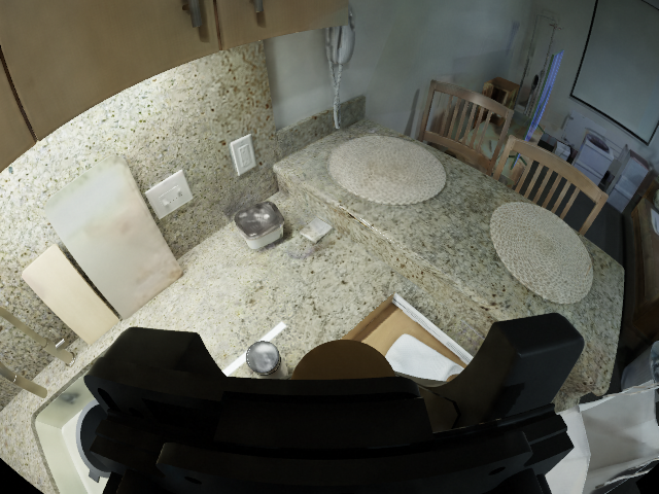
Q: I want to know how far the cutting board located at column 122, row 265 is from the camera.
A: 24.9 in.
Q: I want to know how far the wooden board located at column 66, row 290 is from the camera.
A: 21.0 in.
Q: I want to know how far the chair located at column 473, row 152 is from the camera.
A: 55.2 in.
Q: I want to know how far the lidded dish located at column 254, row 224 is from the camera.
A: 32.8 in.
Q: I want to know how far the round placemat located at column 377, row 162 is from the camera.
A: 36.6 in.
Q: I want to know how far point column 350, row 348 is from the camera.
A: 5.3 in.
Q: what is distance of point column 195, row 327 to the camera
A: 27.2 in.
